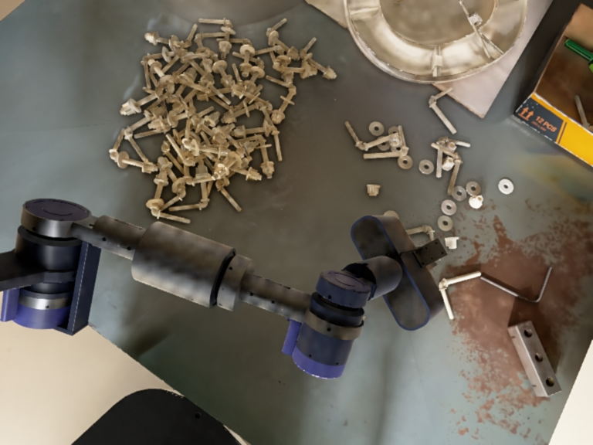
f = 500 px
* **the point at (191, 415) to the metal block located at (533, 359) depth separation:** 29.0cm
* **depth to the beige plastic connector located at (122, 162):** 84.8cm
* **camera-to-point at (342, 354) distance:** 53.0cm
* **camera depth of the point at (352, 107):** 96.6cm
